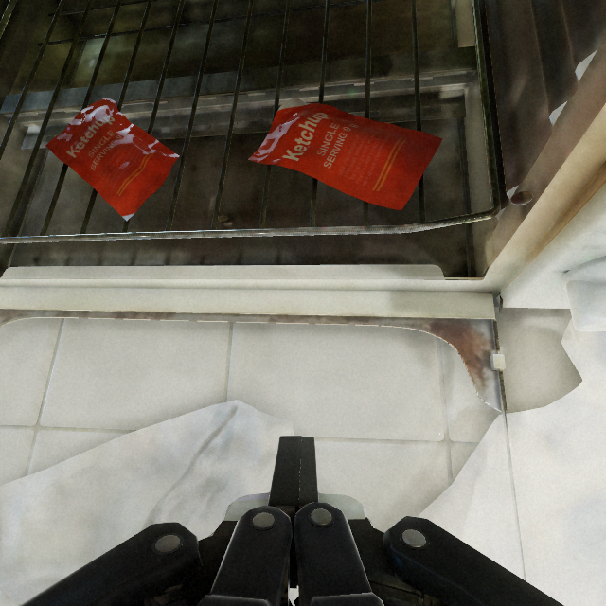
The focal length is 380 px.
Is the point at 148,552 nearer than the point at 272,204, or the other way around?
the point at 148,552

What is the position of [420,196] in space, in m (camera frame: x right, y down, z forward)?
(0.044, -0.040, 0.143)

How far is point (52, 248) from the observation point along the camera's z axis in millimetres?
226

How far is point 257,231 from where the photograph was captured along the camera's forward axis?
14.7cm

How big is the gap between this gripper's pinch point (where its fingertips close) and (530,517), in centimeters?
10.7

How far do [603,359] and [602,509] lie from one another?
0.200 feet

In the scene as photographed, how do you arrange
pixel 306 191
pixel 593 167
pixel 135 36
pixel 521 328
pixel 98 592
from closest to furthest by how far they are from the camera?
pixel 98 592
pixel 593 167
pixel 521 328
pixel 306 191
pixel 135 36

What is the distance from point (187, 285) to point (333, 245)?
0.08 meters

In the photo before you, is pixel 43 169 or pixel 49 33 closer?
pixel 49 33

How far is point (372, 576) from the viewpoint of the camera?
74 mm

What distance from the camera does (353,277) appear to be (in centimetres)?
17.2

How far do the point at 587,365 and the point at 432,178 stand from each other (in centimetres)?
11.1

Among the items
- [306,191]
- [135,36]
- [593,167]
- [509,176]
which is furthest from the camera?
[135,36]

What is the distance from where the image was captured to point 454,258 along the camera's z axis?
0.18 meters

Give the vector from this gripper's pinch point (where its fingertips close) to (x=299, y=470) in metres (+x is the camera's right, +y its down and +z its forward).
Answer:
(0.001, -0.008, -0.024)

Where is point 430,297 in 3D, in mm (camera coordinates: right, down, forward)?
(57, -2, 170)

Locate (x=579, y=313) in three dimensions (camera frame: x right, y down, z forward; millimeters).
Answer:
(90, 4, 123)

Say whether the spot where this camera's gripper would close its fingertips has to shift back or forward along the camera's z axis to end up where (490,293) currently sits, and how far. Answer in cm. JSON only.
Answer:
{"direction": "forward", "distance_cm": 3.9}

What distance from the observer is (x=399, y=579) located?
7.2cm

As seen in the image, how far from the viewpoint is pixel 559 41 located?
0.10 m

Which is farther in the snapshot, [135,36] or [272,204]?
[135,36]

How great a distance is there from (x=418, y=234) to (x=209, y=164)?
12.8 cm

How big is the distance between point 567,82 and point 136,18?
293 millimetres

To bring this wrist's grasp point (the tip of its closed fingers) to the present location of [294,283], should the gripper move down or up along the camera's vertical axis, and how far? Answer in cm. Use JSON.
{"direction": "up", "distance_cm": 6.3}

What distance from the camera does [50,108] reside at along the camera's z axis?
0.20m

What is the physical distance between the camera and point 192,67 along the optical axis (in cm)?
25.6

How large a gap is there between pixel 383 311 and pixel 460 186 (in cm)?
8.0
